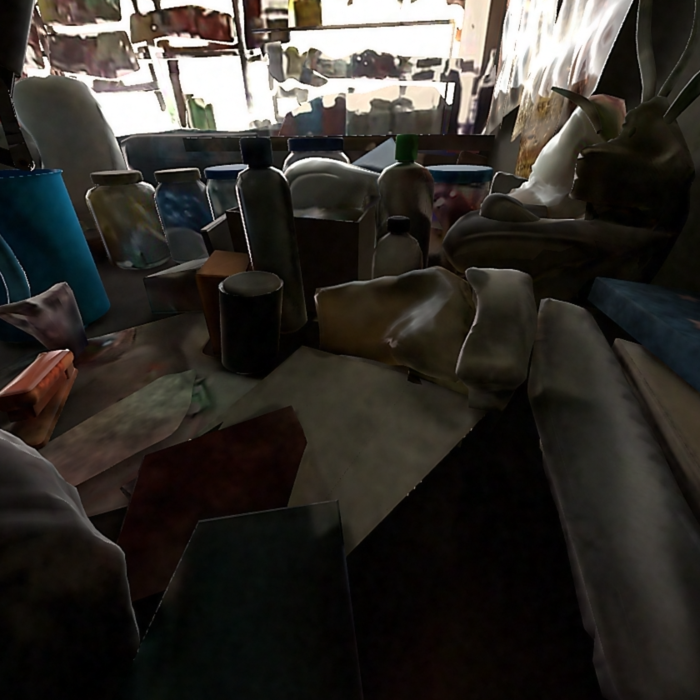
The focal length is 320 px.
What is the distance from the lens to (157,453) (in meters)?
0.207

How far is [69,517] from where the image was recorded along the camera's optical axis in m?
0.101

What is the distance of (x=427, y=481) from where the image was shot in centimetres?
22.8

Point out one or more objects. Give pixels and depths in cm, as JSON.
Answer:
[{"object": "paper sheet", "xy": [368, 465], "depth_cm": 19.7}, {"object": "orange stapler", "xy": [31, 411], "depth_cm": 23.0}, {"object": "bottle", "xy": [272, 218], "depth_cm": 29.7}, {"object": "black cylindrical container", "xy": [237, 319], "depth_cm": 27.9}]

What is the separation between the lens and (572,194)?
1.108ft

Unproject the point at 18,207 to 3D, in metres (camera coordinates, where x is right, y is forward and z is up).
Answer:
(-0.326, 0.306, 0.144)

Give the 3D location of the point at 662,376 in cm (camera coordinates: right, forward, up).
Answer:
(20.5, 21.2, -1.5)

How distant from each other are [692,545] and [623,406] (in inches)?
3.07

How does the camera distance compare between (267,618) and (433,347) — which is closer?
(267,618)

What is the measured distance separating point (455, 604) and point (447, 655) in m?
0.020

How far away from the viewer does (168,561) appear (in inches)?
6.30

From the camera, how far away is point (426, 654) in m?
0.159

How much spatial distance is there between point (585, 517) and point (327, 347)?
0.218m

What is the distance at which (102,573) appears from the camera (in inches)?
3.85

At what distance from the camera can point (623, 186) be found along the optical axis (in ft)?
1.000

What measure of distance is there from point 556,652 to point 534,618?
12 mm

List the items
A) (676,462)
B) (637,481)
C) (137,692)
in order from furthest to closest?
(676,462), (637,481), (137,692)

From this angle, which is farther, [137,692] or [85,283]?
[85,283]
